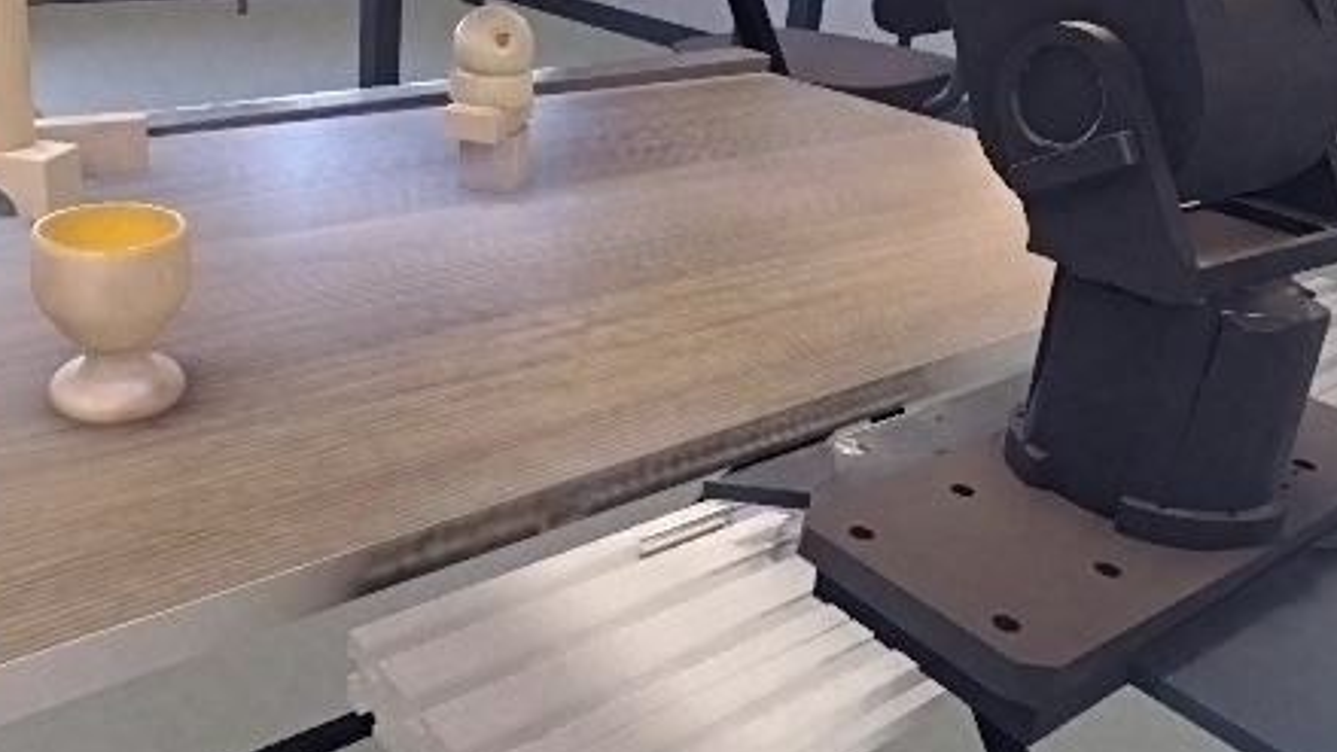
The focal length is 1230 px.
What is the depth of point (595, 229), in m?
0.585
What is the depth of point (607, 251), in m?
0.558
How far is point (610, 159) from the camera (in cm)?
70.0
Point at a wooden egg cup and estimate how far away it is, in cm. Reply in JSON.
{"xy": [123, 281], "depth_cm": 36.7}
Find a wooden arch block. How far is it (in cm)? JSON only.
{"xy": [56, 187], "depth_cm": 55.4}
